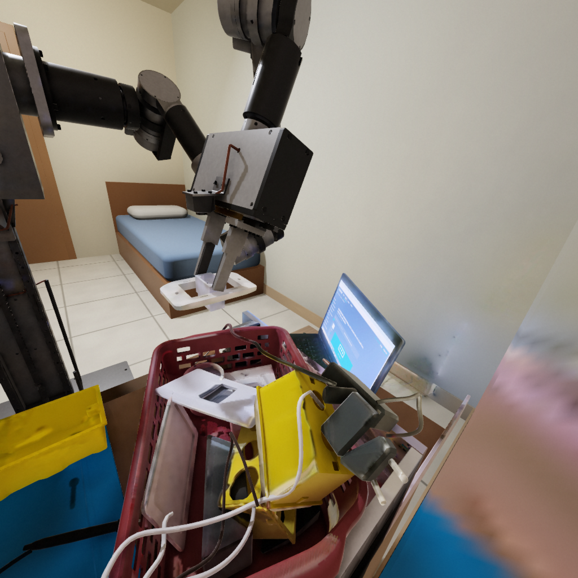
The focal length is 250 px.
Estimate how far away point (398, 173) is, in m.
1.408
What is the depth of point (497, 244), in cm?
115.5
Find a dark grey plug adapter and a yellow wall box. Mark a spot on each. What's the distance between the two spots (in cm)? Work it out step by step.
Dark grey plug adapter: pixel (366, 464), depth ~ 17.6 cm
Yellow wall box: pixel (40, 442), depth ~ 29.9 cm
Offset across the image ~ 35.1 cm
Depth offset = 29.9 - 17.6 = 12.3 cm
Total distance = sqrt(offset across the image**2 + depth offset**2) = sqrt(35.1**2 + 12.3**2) = 37.2 cm
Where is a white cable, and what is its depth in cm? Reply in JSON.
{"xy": [183, 528], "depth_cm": 18.1}
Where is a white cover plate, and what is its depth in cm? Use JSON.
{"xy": [189, 390], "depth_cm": 30.1}
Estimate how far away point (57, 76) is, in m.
0.462
